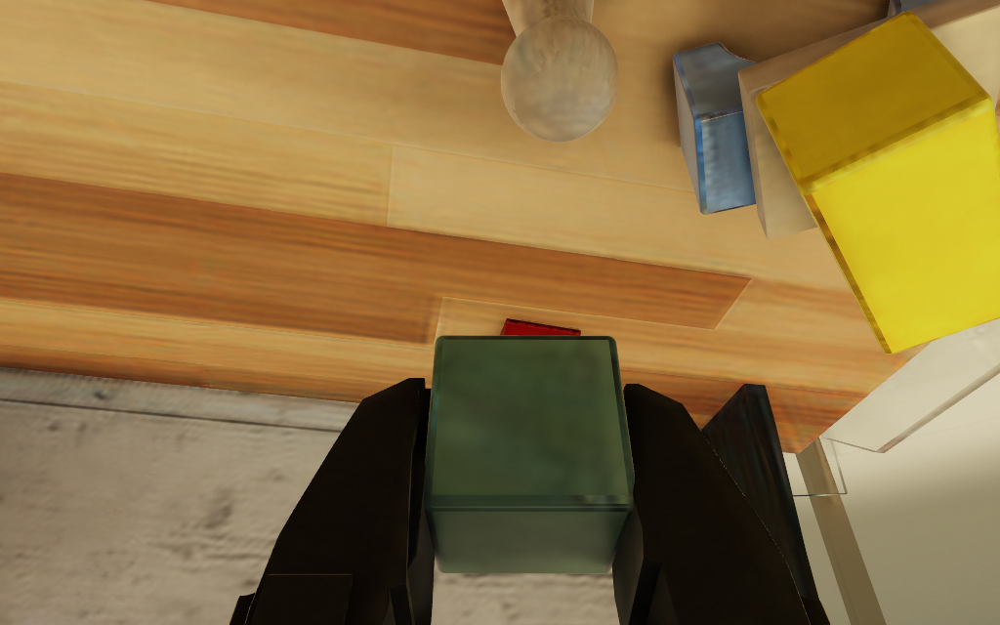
Q: Is the yellow block at column 906, row 182 right of the gripper or left of it?
1: right 2: left
A: 1
Q: How far across, left or right, is the wooden pin at column 567, row 88 from the jaws?
A: right 0.006m
Q: Tool tip moves 0.04m along its heading. Still short of the yellow block at column 906, row 182 afterwards?
1: Yes 2: No
A: 2
Q: Along the gripper's pointing direction, how far is the fingertip plane from the wooden pin at column 567, row 88?
A: 0.022m
